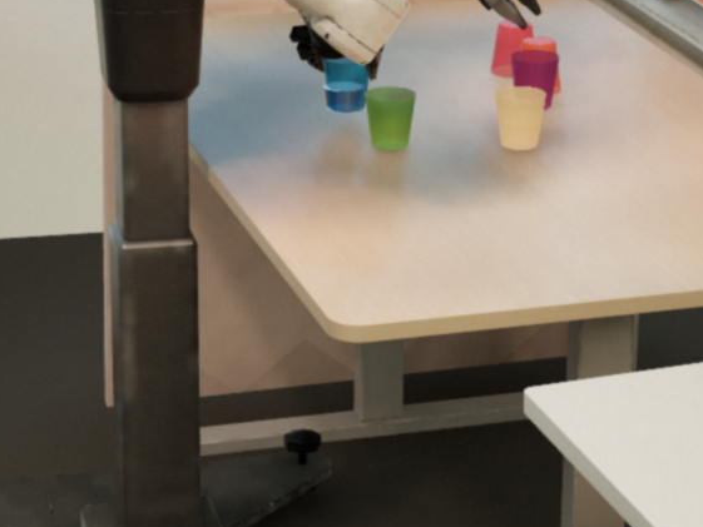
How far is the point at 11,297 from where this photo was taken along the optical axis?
5.527 meters

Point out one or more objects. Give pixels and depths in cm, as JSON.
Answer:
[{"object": "yellow plastic cup", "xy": [516, 103], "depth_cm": 400.6}, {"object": "green plastic cup", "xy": [391, 134], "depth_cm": 402.2}]

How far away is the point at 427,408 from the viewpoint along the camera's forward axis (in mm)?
4912

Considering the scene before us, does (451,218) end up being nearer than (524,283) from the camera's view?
No

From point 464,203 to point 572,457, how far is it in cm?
87.8

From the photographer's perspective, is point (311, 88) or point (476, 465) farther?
point (476, 465)

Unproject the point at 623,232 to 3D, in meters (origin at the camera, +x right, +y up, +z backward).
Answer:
(0.376, 0.043, -3.696)

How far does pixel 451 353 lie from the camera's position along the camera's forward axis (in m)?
5.162

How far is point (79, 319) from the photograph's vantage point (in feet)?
17.744

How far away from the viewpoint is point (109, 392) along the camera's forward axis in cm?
497.8

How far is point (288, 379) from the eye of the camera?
5078 millimetres

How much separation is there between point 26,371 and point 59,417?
0.240m

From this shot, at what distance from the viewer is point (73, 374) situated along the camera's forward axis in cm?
513.4

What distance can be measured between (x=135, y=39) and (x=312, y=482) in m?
1.035

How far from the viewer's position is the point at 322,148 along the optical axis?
4.049 metres

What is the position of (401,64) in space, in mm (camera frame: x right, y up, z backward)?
(84, 335, -4490)

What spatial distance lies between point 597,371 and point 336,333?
512 millimetres

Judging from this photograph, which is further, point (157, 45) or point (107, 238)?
point (107, 238)
